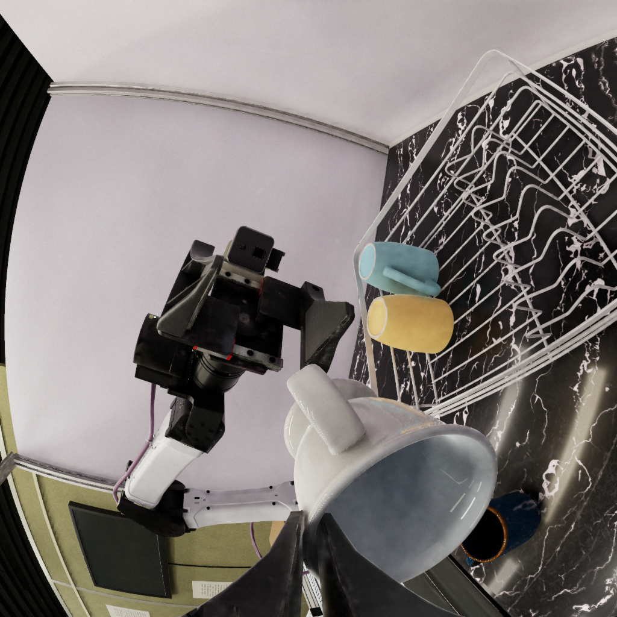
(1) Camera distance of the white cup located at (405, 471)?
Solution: 155 mm
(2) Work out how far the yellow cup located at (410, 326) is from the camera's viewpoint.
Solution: 386 mm
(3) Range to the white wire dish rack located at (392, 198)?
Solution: 438 mm
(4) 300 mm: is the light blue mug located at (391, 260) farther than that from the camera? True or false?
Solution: True
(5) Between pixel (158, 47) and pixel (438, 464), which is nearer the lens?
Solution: Pixel (438, 464)
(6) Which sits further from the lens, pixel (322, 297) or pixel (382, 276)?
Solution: Pixel (382, 276)
